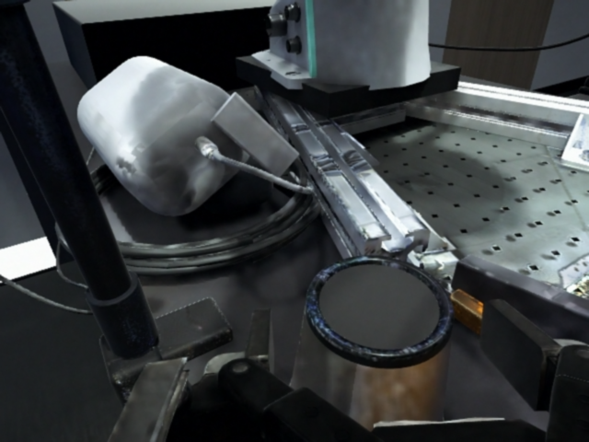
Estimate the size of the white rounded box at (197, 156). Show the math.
True span ≈ 16.1 cm
Edges: (110, 72), (250, 207)
Apparent span = sqrt((250 - 110)^2 + (207 - 72)^2) = 194 px
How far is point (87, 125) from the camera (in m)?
0.32
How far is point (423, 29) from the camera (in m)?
0.39
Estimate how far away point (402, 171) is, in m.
0.37
